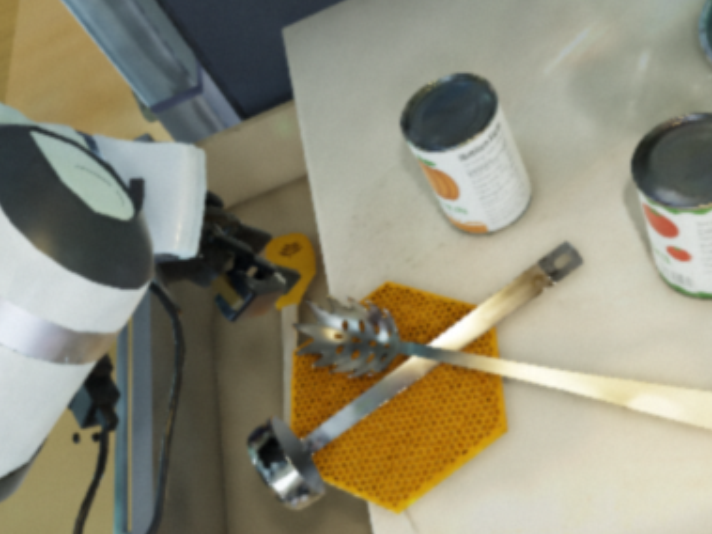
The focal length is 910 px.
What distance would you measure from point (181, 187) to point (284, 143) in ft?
1.99

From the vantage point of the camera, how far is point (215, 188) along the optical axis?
1135mm

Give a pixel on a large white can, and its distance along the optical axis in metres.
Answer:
[464, 130], 0.669 metres

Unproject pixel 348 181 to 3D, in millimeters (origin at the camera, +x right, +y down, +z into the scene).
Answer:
(-7, -80, 842)

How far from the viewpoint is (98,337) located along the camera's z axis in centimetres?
41.5

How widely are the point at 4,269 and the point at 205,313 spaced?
674mm

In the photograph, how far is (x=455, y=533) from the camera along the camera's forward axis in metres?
0.62

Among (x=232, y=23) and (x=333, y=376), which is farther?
(x=232, y=23)

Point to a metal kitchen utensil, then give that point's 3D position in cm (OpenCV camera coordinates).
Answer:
[275, 444], at (-5.6, 12.3, 62.7)

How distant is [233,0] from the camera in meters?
0.97

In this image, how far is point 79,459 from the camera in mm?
1973

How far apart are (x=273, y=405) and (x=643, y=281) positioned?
44.3 cm

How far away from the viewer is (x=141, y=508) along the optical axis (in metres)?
0.79

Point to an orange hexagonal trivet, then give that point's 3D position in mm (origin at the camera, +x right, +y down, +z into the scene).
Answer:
(474,412), at (85, 105, 658)

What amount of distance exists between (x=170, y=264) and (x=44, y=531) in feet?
5.07

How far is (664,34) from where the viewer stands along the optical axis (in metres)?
0.79

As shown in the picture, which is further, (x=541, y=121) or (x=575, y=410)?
(x=541, y=121)

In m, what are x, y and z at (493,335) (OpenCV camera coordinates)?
(0.103, 0.051, 0.686)

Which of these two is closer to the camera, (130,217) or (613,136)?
(130,217)

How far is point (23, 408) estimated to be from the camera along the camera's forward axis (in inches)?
16.22
